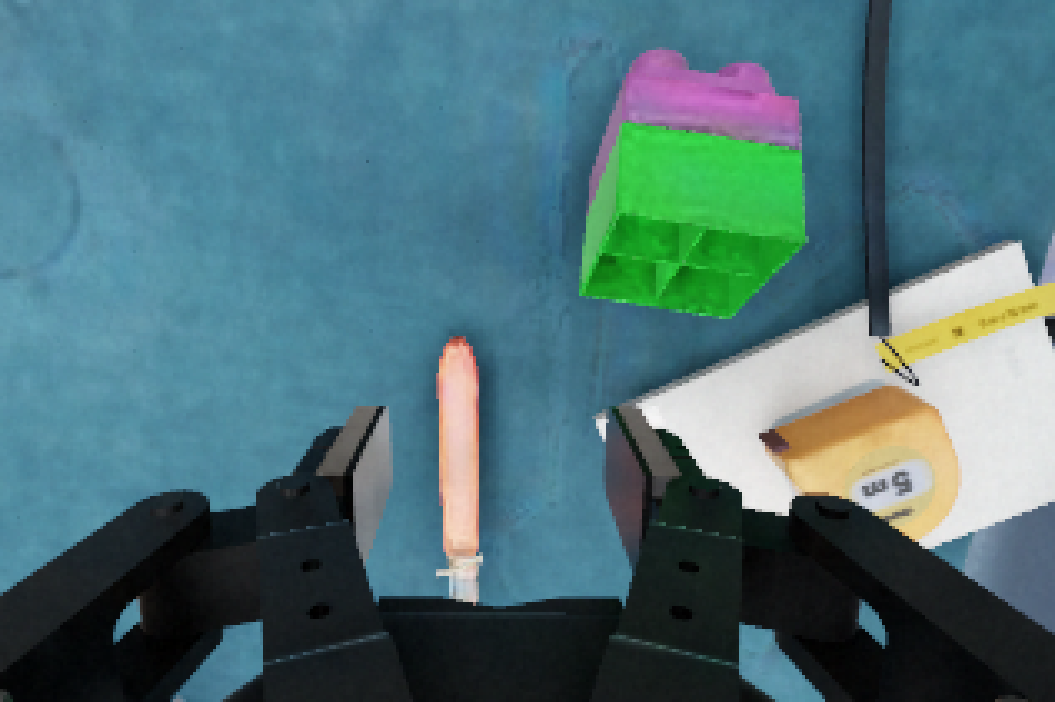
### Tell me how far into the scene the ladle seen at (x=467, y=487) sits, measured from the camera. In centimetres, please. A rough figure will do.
30 centimetres.

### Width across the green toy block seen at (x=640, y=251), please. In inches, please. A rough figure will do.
3 inches.

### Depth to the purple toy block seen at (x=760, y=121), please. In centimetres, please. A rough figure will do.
23 centimetres.

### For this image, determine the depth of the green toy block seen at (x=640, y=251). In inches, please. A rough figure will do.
9 inches.

